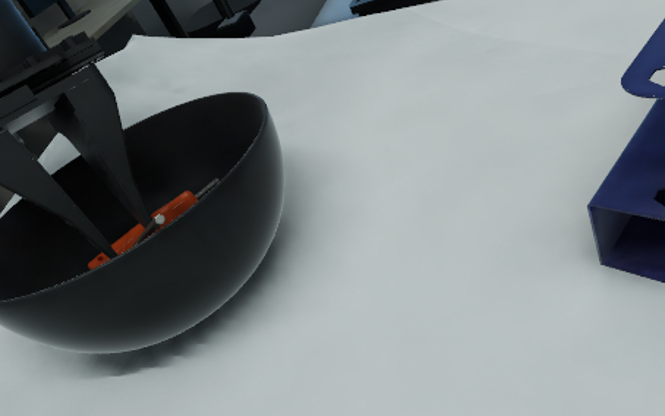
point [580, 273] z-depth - 8.3 inches
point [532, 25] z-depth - 14.7 inches
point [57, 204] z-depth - 9.9 inches
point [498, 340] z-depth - 8.1 inches
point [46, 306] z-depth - 8.4 inches
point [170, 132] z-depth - 13.9 inches
